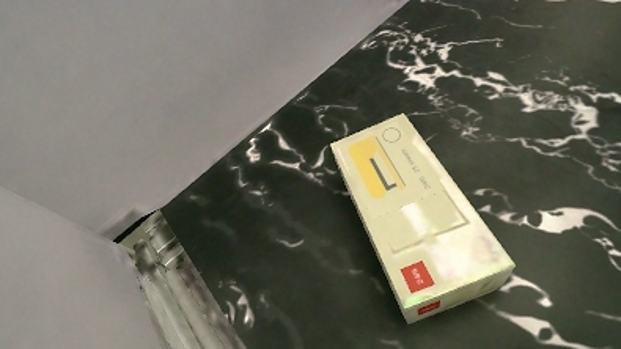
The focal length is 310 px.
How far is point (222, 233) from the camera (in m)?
0.232
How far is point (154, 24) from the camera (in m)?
0.219
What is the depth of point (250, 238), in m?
0.223
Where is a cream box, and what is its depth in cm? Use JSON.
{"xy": [440, 255], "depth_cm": 14.5}
